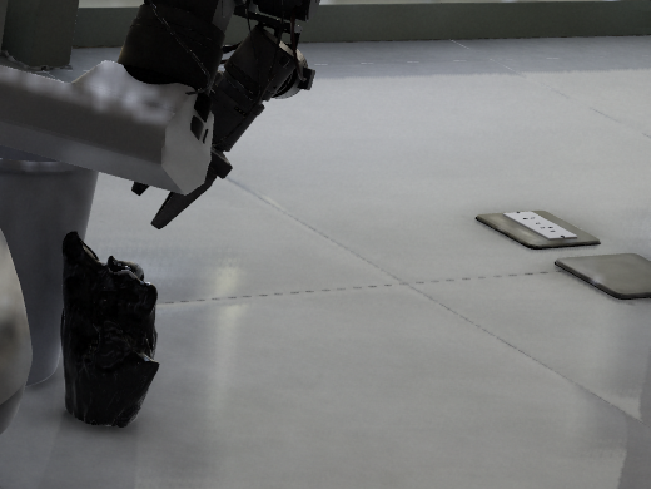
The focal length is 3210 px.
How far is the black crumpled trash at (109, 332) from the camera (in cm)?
323.0
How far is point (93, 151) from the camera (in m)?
2.695
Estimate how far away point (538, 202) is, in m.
4.163
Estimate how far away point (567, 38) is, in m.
5.031
